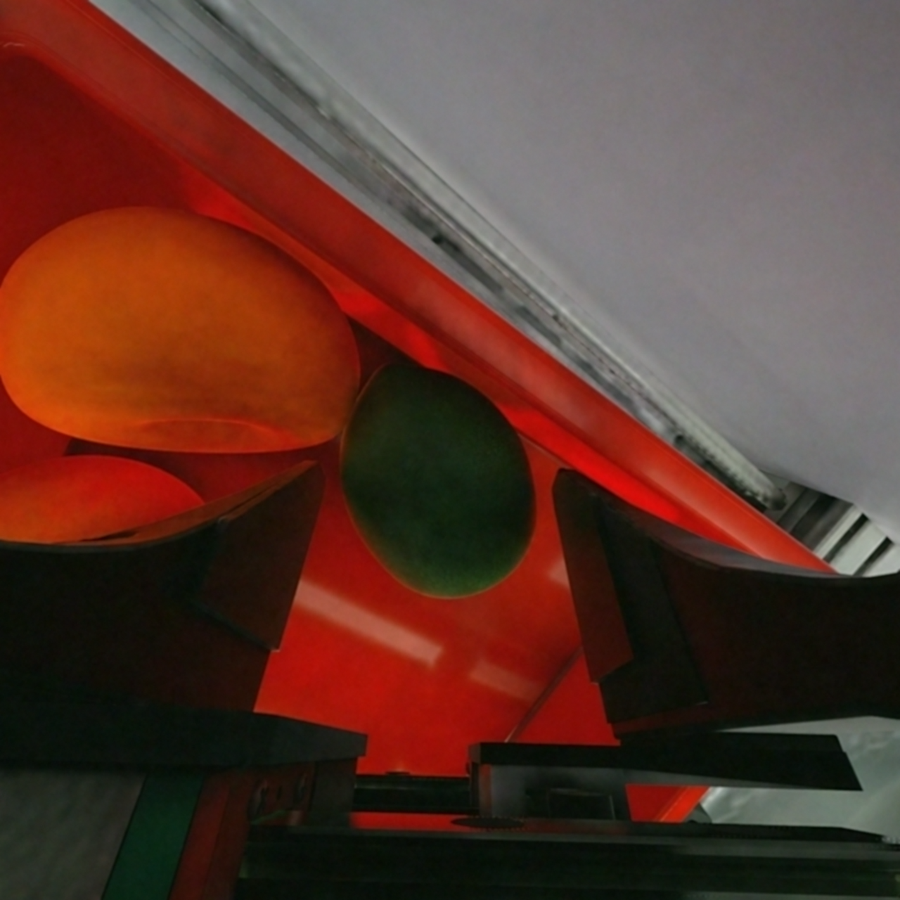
Moving straight along its axis, the tool tip reaches the level of the spot at pixel column 158, row 130 after 1.4 cm.
The off-center distance of the spot at pixel column 158, row 130 from the gripper centerline is 5.3 cm to the left.
From the end effector fingertips to the spot at pixel column 199, row 207 it is 11.2 cm.
The gap from the gripper tips to the spot at pixel column 35, row 29 is around 12.7 cm.
